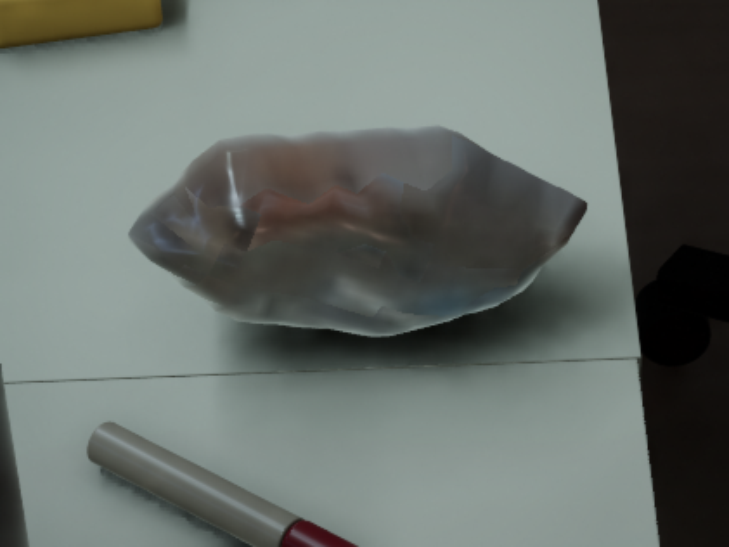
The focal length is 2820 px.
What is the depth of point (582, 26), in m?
1.156
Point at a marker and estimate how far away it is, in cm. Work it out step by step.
Pixel: (203, 495)
Opposite edges: (208, 522), (229, 481)
Apparent span = √((229 − 208)² + (522 − 481)²) = 46 px
Physical span ≈ 1.5 cm
Depth = focal length × physical span ÷ apparent span = 2820 × 1.5 ÷ 46 = 92.0 cm
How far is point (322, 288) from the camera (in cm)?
95.6
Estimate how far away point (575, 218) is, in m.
0.984
